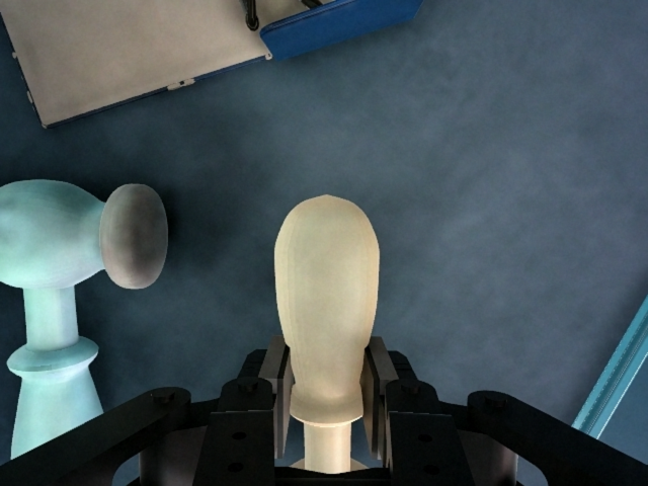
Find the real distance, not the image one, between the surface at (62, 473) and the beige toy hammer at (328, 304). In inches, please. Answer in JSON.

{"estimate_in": 2.8}

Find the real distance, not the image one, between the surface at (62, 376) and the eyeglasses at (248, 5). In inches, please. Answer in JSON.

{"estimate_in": 5.4}

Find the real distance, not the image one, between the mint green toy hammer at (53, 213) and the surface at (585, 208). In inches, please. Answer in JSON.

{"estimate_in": 7.3}

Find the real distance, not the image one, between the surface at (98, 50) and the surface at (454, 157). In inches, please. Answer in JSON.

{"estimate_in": 5.3}

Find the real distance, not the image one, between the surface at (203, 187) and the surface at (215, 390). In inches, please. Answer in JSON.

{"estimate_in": 3.1}

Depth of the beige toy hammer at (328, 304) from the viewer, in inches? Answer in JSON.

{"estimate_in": 5.1}

